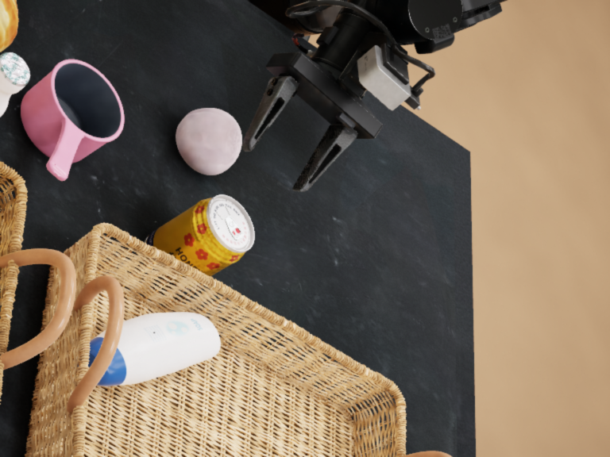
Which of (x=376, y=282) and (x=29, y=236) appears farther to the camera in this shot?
(x=376, y=282)

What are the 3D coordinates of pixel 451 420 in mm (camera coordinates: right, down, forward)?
(147, 193, 2420)

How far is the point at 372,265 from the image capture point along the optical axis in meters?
2.447

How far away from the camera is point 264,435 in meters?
2.192

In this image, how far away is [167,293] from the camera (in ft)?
7.064

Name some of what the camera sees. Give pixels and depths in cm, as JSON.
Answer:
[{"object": "pink saucepan", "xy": [85, 104], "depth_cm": 221.0}, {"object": "basket", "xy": [256, 407], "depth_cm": 220.6}]

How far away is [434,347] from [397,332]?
0.180 ft

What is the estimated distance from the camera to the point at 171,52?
2.372m

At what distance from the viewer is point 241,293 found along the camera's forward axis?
2274 mm

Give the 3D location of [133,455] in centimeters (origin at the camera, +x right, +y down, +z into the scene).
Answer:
(-14.6, 19.4, 205.4)

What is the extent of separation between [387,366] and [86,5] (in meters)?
0.463

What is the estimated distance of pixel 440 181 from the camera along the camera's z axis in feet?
8.561

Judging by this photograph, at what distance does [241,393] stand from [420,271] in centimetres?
37.1

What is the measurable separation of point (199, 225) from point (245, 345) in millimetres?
132

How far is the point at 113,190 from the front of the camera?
87.08 inches

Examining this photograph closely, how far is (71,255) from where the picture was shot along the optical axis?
2079 mm

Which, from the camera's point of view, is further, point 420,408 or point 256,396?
point 420,408

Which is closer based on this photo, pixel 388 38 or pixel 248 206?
pixel 388 38
